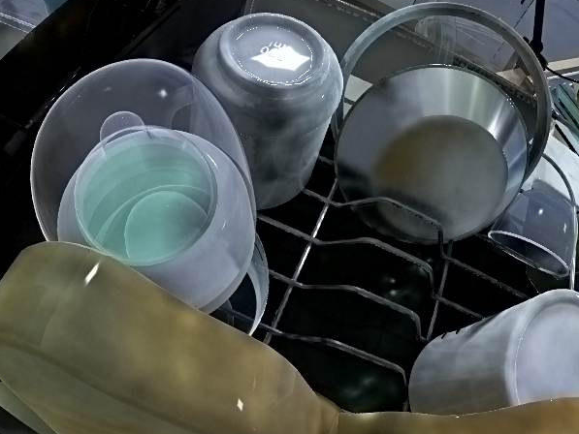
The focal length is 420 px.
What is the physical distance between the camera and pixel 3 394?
0.746 ft

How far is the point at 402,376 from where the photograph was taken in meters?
0.20

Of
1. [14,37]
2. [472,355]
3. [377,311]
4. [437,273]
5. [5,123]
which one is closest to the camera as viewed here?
[5,123]

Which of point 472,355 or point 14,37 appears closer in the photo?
point 472,355

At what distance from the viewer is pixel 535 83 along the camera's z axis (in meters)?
0.22

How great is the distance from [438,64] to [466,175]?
0.222ft

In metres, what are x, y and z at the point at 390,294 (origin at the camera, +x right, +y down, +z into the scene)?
(0.076, 0.058, 0.302)

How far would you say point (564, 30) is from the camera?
56.22 inches

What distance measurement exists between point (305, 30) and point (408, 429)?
18.9cm

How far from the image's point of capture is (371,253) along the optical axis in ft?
1.03

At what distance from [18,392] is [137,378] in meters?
0.04

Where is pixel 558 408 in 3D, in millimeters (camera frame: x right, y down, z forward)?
(73, 52, 88)

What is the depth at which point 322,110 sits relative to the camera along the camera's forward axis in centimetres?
19.4

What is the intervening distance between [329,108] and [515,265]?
245 millimetres

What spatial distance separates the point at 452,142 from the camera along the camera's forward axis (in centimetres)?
22.0

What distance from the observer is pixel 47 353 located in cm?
6.0

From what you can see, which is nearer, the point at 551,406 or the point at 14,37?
the point at 551,406
